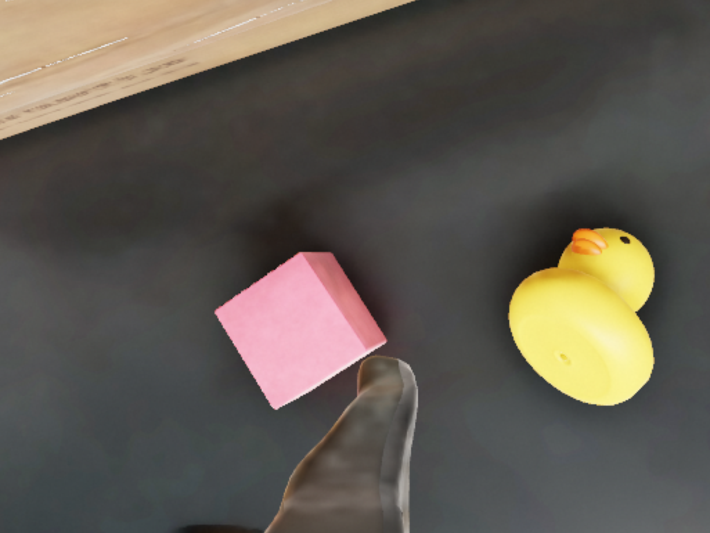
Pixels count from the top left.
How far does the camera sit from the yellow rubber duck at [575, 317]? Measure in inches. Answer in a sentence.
Seen from the camera, the yellow rubber duck at [575, 317] lies at a depth of 10.5 inches.
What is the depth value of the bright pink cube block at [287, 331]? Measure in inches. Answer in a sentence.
The bright pink cube block at [287, 331] is at a depth of 11.5 inches.
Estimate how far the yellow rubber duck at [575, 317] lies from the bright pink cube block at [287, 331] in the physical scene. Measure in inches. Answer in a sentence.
The Euclidean distance from the bright pink cube block at [287, 331] to the yellow rubber duck at [575, 317] measures 3.4 inches.
